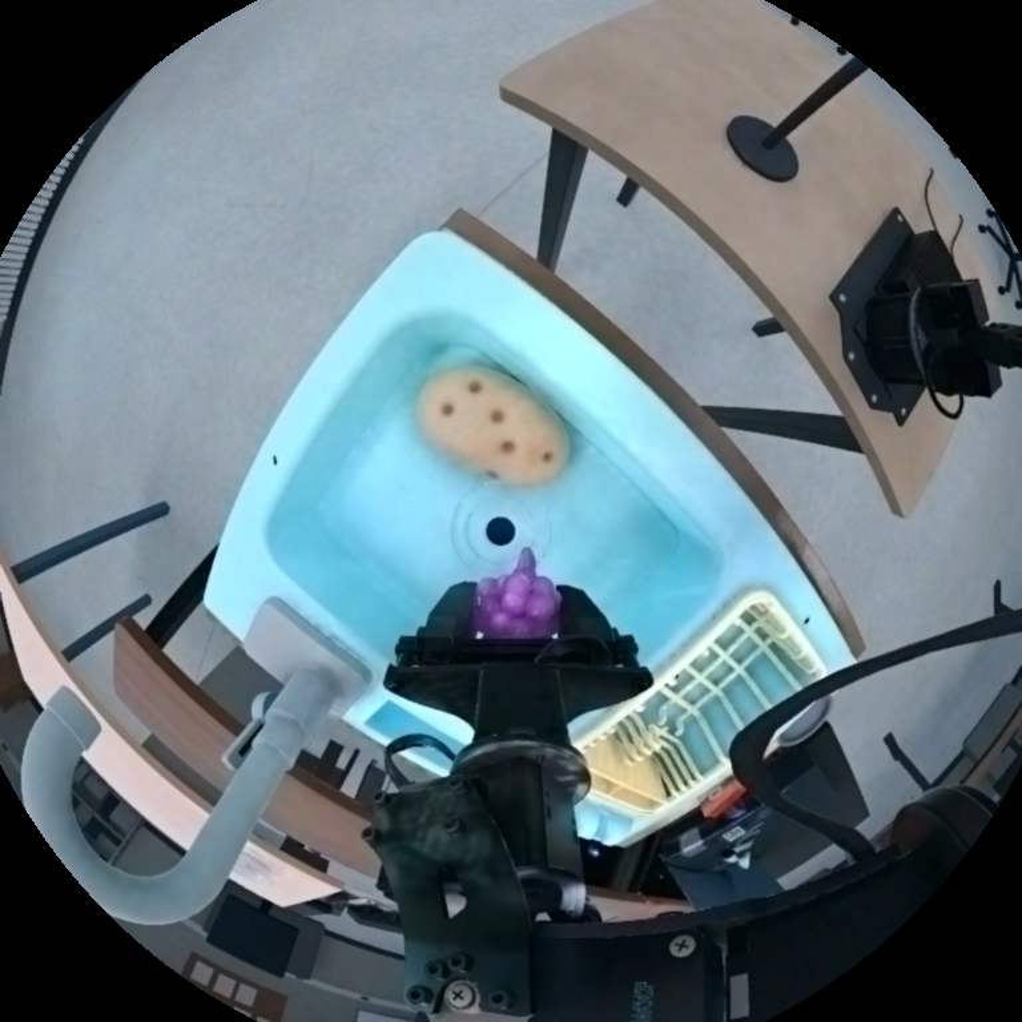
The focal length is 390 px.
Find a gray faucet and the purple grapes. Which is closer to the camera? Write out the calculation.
Gray faucet: pixel (270, 634), depth: about 18.7 cm
Purple grapes: pixel (514, 600), depth: about 16.3 cm
Comparison: 16.3 < 18.7
Closer to the camera: purple grapes
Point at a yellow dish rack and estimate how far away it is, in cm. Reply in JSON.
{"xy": [634, 779], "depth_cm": 22.7}
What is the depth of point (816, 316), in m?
0.23
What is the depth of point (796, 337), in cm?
25.4
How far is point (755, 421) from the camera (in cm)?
61.3
